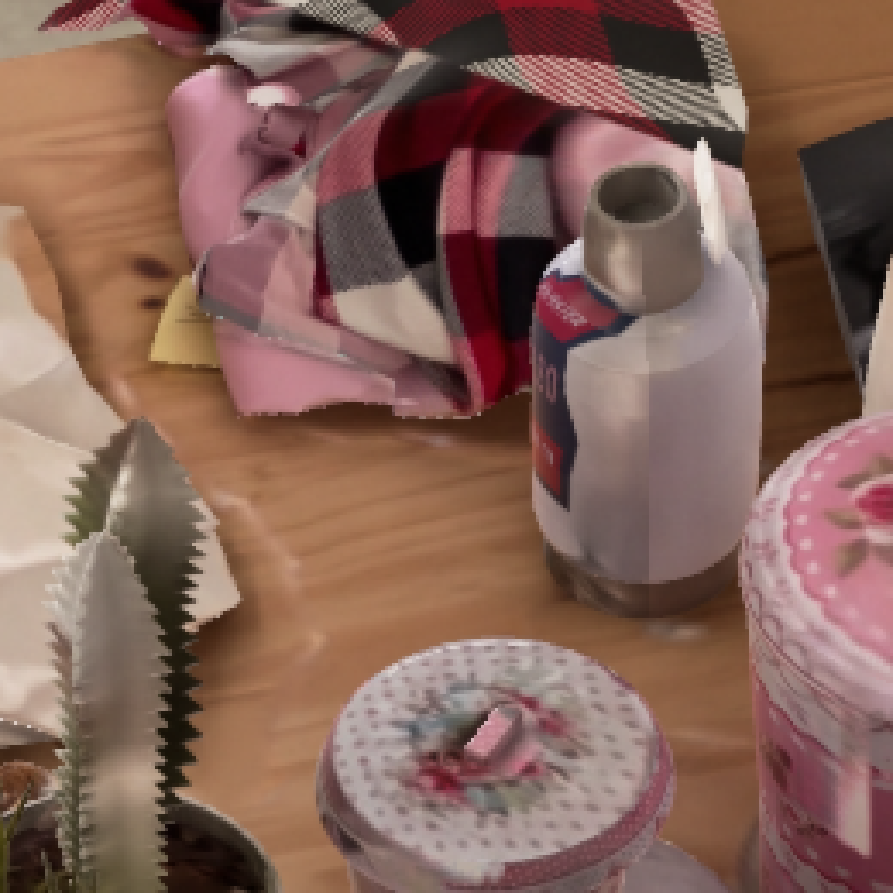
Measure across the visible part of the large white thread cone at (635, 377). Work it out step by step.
True size ≈ 8.3 cm
Opposite edges: (533, 377), (761, 377)
Size in pixels = 761 - 533 = 228 px
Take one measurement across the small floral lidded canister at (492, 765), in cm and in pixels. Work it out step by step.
True size ≈ 11.8 cm
Opposite edges: (315, 765), (672, 765)
Size in pixels = 672 - 315 = 357 px
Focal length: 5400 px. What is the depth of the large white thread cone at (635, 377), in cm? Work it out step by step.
Distance from the camera = focal length · true size / size in pixels = 5400 · 8.3 / 228 = 196.6 cm
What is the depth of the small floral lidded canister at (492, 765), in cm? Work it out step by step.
Distance from the camera = focal length · true size / size in pixels = 5400 · 11.8 / 357 = 178.5 cm
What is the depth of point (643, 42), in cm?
216.4
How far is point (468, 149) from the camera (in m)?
2.076
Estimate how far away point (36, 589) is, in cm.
197.5
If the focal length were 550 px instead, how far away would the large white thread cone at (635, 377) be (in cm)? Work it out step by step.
Distance from the camera = focal length · true size / size in pixels = 550 · 8.3 / 228 = 20.0 cm
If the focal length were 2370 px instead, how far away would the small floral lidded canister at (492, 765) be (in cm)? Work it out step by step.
Distance from the camera = focal length · true size / size in pixels = 2370 · 11.8 / 357 = 78.3 cm
